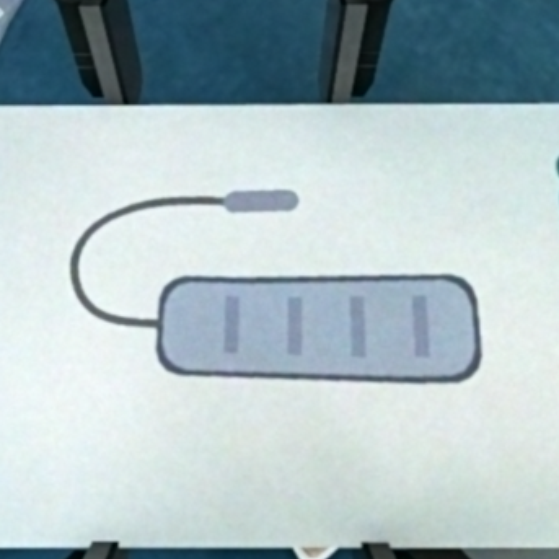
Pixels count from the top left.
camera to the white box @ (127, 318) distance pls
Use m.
approximately 0.133 m
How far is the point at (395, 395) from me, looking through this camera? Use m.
approximately 0.137 m
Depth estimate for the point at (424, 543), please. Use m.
approximately 0.137 m
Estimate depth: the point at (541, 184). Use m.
approximately 0.141 m
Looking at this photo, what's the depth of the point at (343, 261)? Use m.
approximately 0.137 m
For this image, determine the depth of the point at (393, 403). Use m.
approximately 0.137 m
